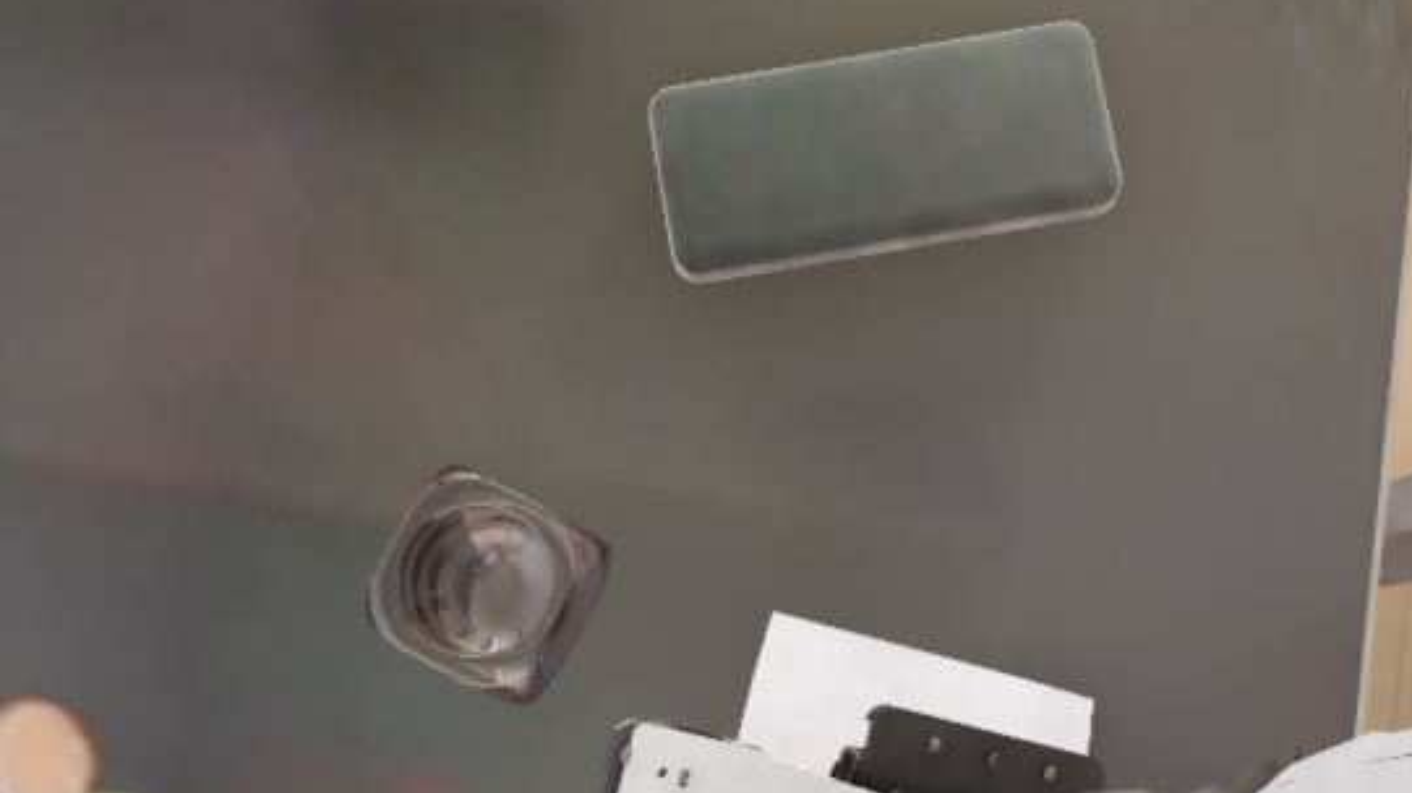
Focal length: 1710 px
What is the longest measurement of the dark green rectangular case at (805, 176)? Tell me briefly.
Roughly 154 millimetres at its longest.
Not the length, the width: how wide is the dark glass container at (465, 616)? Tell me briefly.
68 millimetres or so.
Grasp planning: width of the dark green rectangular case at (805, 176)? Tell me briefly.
My estimate is 67 millimetres.
